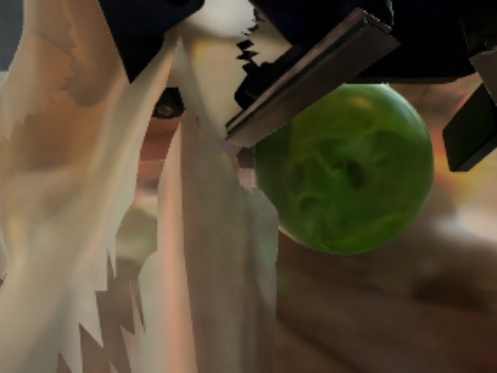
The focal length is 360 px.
### tool tip to the spot at x=336, y=267, distance please
In cm, please. No need to be exact. Format: JSON
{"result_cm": 5}

### how much distance between gripper fingers and the spot at x=338, y=272
In cm, please. No need to be exact. Format: JSON
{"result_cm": 5}

